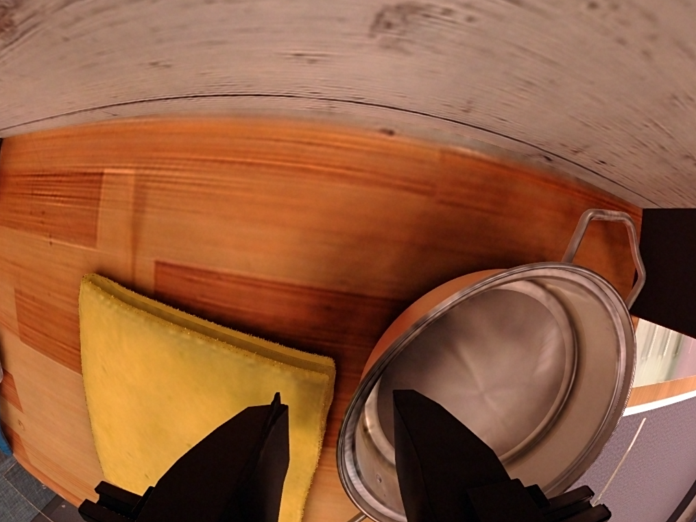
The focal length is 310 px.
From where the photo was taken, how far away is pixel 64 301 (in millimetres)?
96

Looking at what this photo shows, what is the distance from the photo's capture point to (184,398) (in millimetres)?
89

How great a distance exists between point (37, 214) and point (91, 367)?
7.6 centimetres

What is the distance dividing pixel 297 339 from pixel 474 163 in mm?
80

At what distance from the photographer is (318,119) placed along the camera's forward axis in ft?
0.292

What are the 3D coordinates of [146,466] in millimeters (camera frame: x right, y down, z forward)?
(-88, 90, 95)

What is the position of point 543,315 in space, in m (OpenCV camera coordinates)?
(0.069, 0.019, 0.094)

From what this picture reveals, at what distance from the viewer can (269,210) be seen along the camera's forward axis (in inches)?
3.63

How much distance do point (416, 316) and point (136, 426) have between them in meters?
0.116

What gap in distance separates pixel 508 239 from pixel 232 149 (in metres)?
0.094

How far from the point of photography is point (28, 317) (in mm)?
97

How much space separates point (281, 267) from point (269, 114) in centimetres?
4.9

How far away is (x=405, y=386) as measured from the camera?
97 mm

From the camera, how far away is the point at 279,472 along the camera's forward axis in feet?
0.212

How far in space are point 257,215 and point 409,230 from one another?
47 millimetres

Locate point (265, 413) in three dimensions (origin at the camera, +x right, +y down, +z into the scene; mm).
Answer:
(-20, 37, 68)

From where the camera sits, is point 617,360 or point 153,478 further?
point 153,478

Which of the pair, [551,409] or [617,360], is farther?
[551,409]

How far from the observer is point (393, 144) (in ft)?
0.295

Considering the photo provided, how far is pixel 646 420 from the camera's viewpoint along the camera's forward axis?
77.9 centimetres
